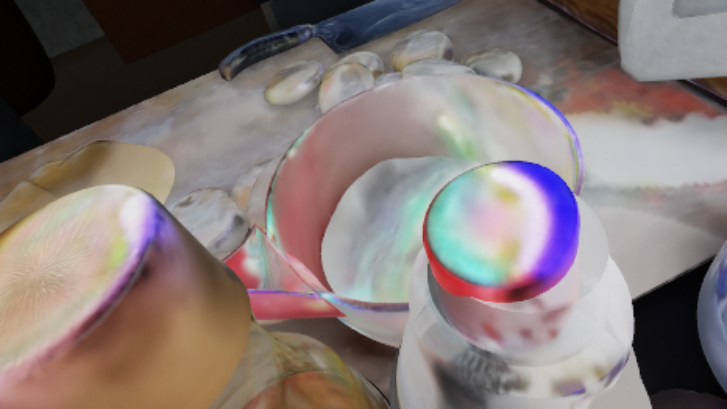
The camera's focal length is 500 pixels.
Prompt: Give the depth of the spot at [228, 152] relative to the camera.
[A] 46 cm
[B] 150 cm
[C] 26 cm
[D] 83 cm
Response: A

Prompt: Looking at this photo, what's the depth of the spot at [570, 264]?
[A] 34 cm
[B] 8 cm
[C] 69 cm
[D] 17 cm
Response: B

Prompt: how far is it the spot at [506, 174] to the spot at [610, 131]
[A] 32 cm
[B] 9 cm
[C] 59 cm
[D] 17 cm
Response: A

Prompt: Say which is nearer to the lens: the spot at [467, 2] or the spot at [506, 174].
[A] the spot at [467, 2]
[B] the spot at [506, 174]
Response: B

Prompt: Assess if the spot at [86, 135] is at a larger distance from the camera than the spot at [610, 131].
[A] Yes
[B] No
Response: A

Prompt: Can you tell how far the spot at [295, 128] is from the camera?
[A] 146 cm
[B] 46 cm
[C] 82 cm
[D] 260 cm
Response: B

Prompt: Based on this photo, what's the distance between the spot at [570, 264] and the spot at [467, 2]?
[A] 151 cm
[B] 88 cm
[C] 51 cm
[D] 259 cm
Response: C

